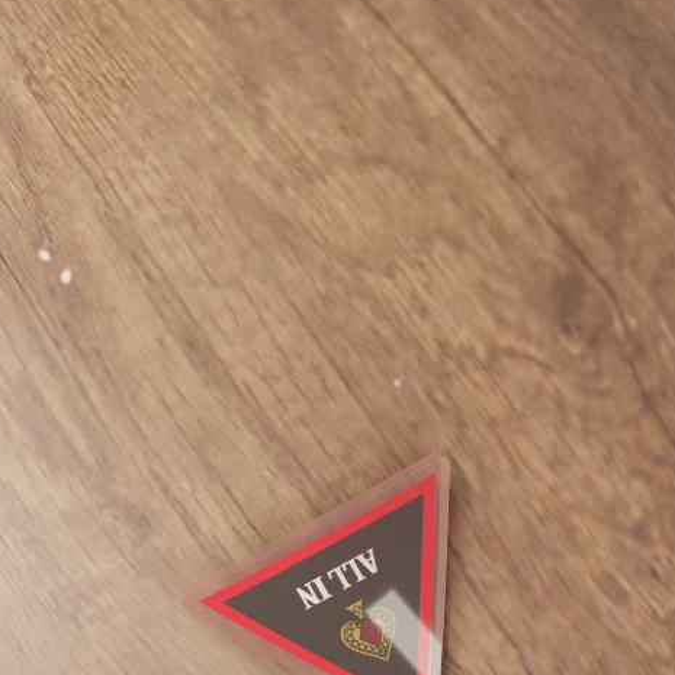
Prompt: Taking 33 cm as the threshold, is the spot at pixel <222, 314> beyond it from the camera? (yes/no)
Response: No

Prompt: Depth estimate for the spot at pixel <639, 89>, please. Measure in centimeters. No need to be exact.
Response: 17

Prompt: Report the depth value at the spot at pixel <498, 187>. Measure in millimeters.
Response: 170

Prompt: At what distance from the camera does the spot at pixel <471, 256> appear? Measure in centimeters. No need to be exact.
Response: 17

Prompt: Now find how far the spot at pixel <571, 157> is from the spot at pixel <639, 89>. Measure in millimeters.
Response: 30

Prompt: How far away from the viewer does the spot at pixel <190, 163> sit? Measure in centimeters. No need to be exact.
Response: 17

